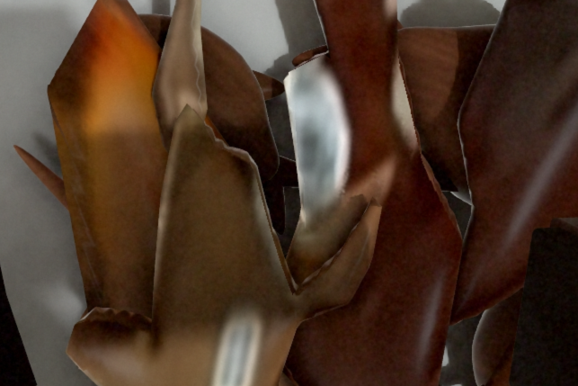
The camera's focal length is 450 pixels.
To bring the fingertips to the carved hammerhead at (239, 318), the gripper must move 0.006 meters left, 0.026 meters down and 0.041 meters forward.
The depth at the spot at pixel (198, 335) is 0.113 meters.
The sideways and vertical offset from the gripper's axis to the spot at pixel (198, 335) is 0.016 meters left and 0.029 meters down.
